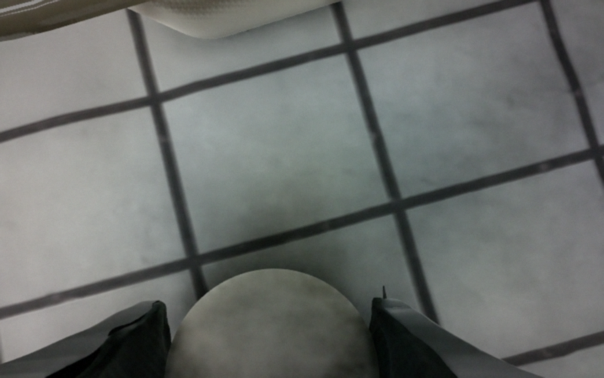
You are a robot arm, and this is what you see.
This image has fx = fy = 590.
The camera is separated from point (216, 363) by 9 centimeters.
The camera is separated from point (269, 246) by 13 centimeters.
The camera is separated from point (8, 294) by 13 centimeters.
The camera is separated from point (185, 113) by 14 centimeters.
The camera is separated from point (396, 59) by 14 centimeters.
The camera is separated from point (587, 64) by 14 centimeters.
